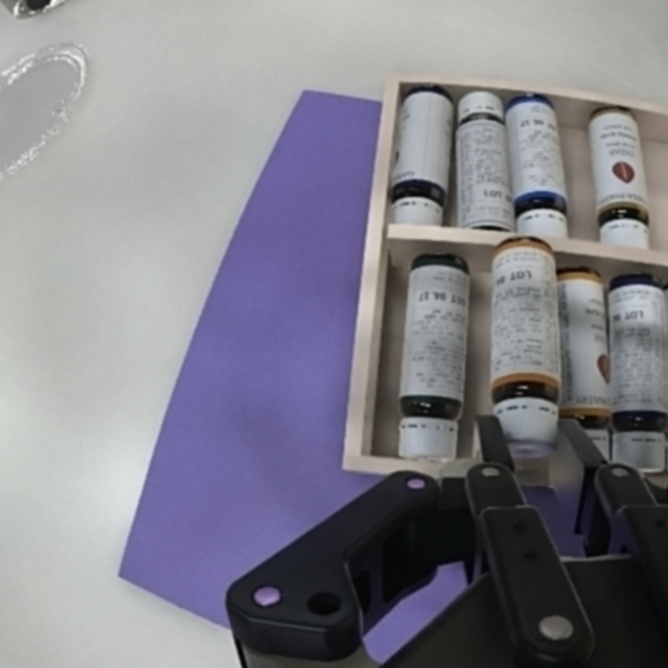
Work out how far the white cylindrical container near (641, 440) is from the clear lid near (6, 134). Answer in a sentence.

A straight line from the white cylindrical container near (641, 440) to the clear lid near (6, 134) would be 415 millimeters long.

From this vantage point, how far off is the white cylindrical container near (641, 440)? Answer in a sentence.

Measured from the camera, the white cylindrical container near (641, 440) is 165 millimeters away.

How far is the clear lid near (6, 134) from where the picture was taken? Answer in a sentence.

The camera is separated from the clear lid near (6, 134) by 312 millimeters.

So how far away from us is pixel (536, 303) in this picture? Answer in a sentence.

The distance from the camera to pixel (536, 303) is 166 millimeters.

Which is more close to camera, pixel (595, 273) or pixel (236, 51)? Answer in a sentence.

Looking at pixel (595, 273) and pixel (236, 51), what sits nearer the lens is pixel (595, 273).

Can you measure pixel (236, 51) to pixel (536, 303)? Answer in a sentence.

Going straight from pixel (236, 51) to pixel (536, 303) covers 242 millimeters.

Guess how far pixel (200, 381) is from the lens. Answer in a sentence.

Relative to the camera, pixel (200, 381) sits at a depth of 228 millimeters.

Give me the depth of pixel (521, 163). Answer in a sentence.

The distance between the lens and pixel (521, 163) is 207 millimeters.

